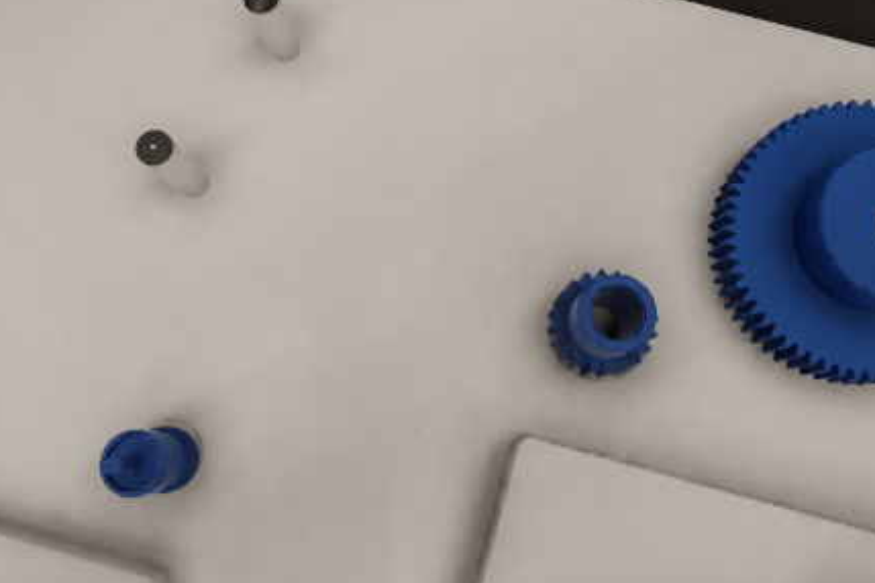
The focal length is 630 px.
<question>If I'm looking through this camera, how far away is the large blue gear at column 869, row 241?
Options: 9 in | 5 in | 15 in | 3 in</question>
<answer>5 in</answer>
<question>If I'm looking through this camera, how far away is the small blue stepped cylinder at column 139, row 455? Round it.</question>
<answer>5 in</answer>
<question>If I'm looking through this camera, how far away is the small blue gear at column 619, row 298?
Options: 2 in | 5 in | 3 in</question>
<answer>5 in</answer>
